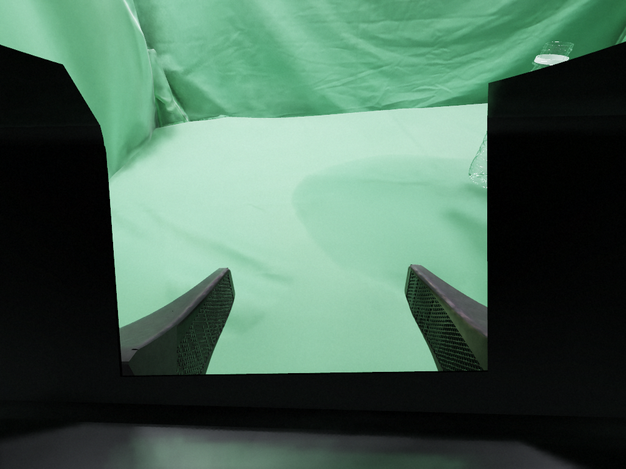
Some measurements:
the point at (422, 176) left/right of gripper: right
the point at (459, 240) left/right of gripper: right
the point at (240, 249) left/right of gripper: left
fingertips to the point at (240, 249) along approach axis: 16.5 centimetres
